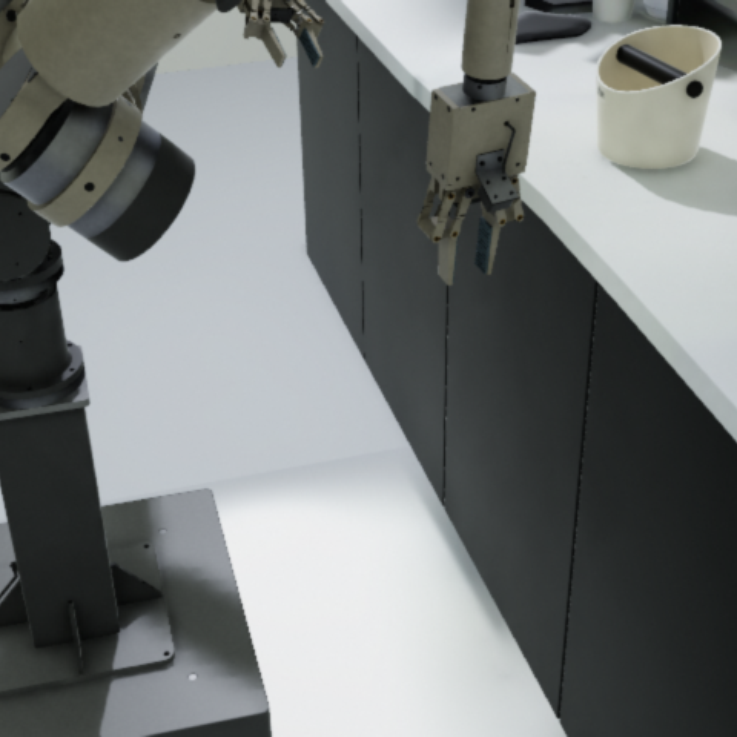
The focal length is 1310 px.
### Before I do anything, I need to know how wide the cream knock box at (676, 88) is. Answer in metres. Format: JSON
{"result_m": 0.14}

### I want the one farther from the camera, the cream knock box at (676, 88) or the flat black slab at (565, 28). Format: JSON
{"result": "flat black slab"}

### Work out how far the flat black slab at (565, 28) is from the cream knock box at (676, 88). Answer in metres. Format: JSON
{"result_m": 0.57}

